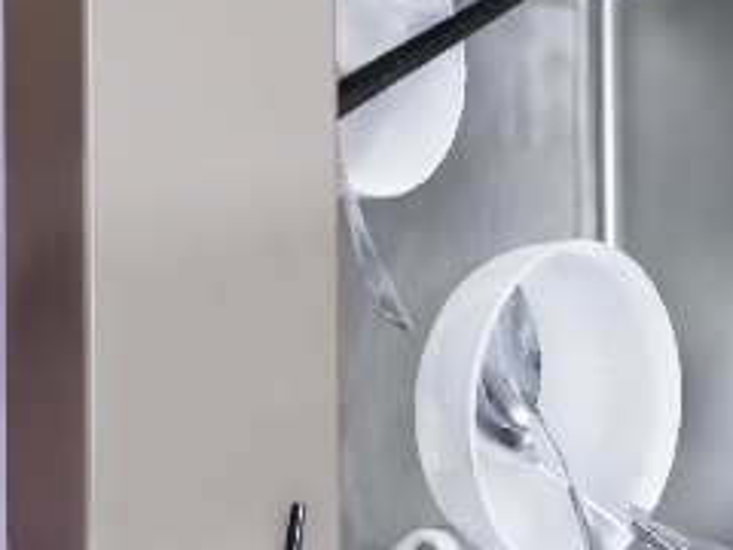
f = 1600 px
Input: Depth estimate for the point at [145, 62], please. Reply in plain English.
Output: It's roughly 44.3 cm from the lens.
Input: Say the depth of the chopstick at [465, 13]. Reply in plain English.
Output: Depth: 69.8 cm.
Input: Which one is farther, camera-wise: the point at [120, 59] or the tableware at [508, 380]? Reply in plain English.
Output: The more distant is the tableware at [508, 380].
